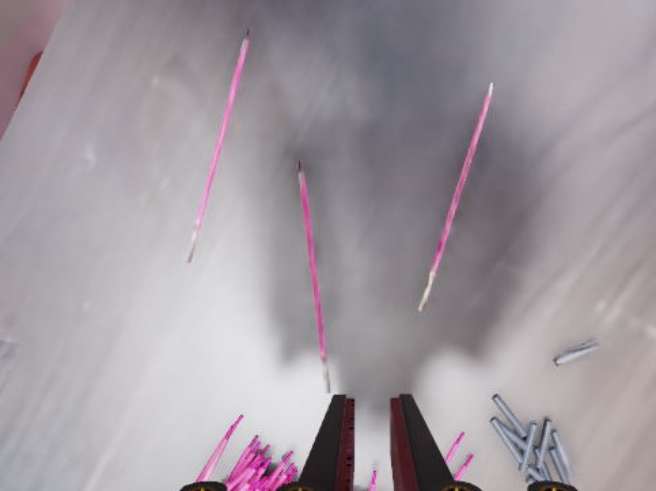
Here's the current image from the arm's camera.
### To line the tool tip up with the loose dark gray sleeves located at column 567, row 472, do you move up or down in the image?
down

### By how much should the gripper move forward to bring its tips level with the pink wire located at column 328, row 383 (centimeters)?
2.9 cm

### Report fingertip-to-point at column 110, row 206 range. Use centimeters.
13.1 cm

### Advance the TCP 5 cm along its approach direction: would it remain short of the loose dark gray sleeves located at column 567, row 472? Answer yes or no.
no

